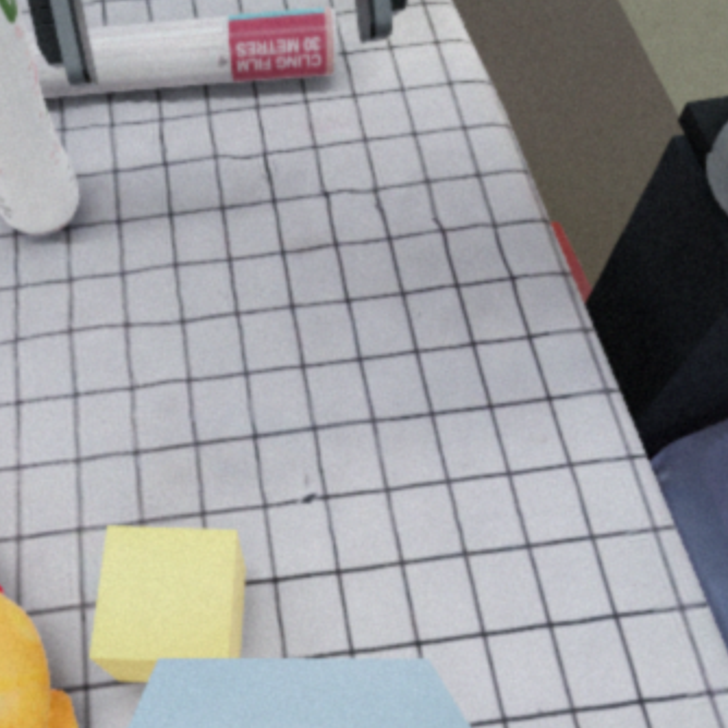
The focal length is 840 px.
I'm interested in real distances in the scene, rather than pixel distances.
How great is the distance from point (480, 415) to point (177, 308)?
0.22 m

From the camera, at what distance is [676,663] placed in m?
0.49

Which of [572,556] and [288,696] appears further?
[572,556]

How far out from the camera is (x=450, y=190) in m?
0.66

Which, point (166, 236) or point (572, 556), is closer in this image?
point (572, 556)

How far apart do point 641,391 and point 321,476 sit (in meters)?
0.39

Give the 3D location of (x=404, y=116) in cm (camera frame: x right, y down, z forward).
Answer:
(2.8, -19.2, 69.6)

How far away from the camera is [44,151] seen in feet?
1.84

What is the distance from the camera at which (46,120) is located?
0.56m

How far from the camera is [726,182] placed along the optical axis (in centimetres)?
64.3

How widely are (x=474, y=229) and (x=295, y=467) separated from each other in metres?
0.23

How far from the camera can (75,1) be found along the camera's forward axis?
0.25 meters

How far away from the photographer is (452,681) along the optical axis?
1.566ft

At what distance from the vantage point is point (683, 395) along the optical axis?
0.79 metres

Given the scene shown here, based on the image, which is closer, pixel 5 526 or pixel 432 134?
pixel 5 526

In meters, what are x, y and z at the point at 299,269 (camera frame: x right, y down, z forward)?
(-0.049, -0.066, 0.616)

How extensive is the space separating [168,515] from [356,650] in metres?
0.14
